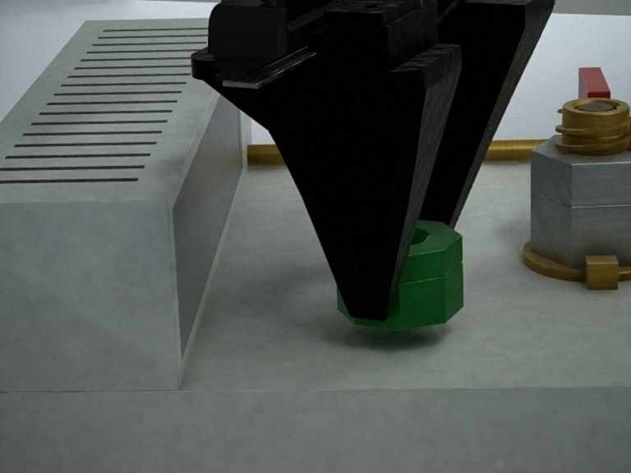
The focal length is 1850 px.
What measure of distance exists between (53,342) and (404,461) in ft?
0.316

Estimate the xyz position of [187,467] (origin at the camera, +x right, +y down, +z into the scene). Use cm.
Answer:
(-3.4, 6.1, 48.6)

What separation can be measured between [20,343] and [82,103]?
0.358 feet

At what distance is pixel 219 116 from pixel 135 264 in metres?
0.126

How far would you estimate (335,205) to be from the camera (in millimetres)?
481

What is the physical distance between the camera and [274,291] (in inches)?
21.63

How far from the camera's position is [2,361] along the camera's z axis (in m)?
0.480

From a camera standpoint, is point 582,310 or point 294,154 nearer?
point 294,154

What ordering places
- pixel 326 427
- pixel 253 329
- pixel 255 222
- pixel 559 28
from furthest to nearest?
1. pixel 559 28
2. pixel 255 222
3. pixel 253 329
4. pixel 326 427

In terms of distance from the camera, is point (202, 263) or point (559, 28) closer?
point (202, 263)

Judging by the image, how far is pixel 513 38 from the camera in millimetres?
495

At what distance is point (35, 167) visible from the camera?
49.5 cm

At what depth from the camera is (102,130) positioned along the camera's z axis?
530 mm

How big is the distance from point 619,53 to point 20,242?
63.7 cm

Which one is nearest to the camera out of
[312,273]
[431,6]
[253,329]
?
[431,6]

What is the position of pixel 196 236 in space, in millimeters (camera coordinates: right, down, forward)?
(-34, 0, 522)

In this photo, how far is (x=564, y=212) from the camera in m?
0.548

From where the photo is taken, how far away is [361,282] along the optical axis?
488 millimetres

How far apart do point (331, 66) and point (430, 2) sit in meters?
0.032

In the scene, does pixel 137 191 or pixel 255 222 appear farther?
pixel 255 222

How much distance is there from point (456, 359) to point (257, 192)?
0.171 m

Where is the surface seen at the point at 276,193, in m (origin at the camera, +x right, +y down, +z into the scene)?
(-0.014, -0.015, 0.646)

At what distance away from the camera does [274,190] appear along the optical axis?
2.129ft
